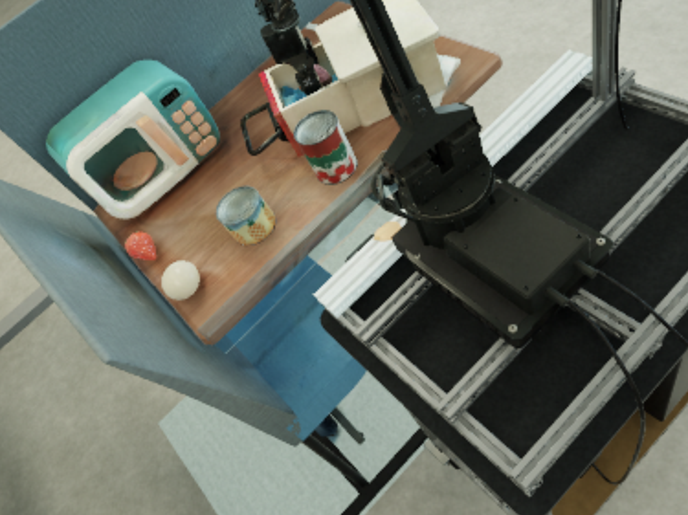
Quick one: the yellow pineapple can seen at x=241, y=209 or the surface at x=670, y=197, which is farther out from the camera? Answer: yellow pineapple can seen at x=241, y=209
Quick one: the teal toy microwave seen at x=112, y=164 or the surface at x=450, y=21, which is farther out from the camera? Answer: surface at x=450, y=21
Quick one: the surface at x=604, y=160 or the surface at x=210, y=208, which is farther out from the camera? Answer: surface at x=210, y=208
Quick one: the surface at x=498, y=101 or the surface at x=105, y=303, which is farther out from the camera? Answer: surface at x=498, y=101
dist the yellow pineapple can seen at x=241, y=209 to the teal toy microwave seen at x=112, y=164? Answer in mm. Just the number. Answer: 231
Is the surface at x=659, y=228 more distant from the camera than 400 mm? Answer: yes
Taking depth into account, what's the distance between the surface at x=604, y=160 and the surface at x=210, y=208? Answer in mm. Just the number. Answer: 555
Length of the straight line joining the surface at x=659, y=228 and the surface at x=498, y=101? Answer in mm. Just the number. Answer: 1176
